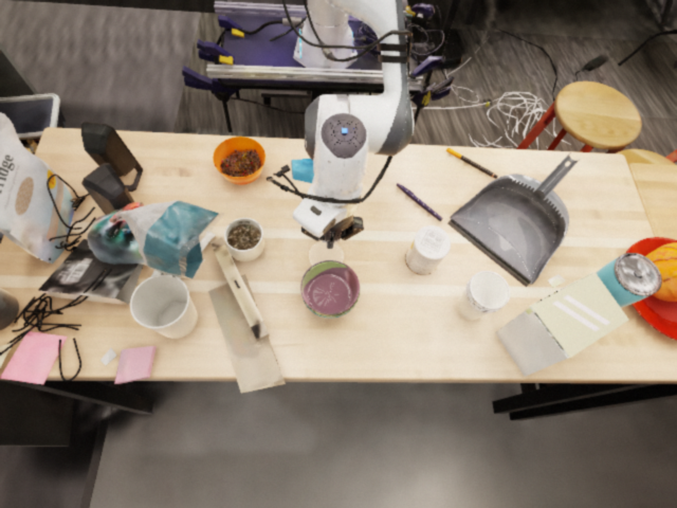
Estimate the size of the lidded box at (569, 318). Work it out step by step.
Real span: about 22.0 cm
Opposite edges: (510, 356), (610, 293)
Span in pixels = sqrt((610 - 510)^2 + (356 - 293)^2) = 118 px
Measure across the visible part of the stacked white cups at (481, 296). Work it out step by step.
Real span: about 7.4 cm
Opposite edges: (467, 282), (495, 311)
Span in pixels = sqrt((495 - 467)^2 + (311 - 282)^2) = 40 px
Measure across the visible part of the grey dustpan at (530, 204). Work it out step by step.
Real span: about 19.9 cm
Opposite edges: (497, 178), (566, 233)
Span in pixels = sqrt((566 - 497)^2 + (233 - 178)^2) = 88 px
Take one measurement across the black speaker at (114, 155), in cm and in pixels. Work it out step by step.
Real span: about 17.8 cm
Opposite edges: (83, 121), (138, 183)
Span in pixels = sqrt((138 - 83)^2 + (183 - 121)^2) = 83 px
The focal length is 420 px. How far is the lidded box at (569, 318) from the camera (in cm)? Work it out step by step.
Depth = focal length * real span / span in pixels = 420 * 22.0 / 118 = 78.3 cm
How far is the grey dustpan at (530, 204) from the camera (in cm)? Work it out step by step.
Depth = focal length * real span / span in pixels = 420 * 19.9 / 88 = 95.0 cm
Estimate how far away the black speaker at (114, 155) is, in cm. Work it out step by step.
Depth = focal length * real span / span in pixels = 420 * 17.8 / 83 = 90.1 cm
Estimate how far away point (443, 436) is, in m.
1.687
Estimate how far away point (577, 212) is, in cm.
103.6
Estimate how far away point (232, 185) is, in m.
0.993
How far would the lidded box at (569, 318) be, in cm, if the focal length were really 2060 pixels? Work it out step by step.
Depth = focal length * real span / span in pixels = 2060 * 22.0 / 118 = 384.1 cm
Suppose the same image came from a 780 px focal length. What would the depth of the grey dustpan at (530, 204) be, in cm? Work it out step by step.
Depth = focal length * real span / span in pixels = 780 * 19.9 / 88 = 176.4 cm
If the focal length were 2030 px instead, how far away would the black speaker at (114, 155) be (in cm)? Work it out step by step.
Depth = focal length * real span / span in pixels = 2030 * 17.8 / 83 = 435.3 cm
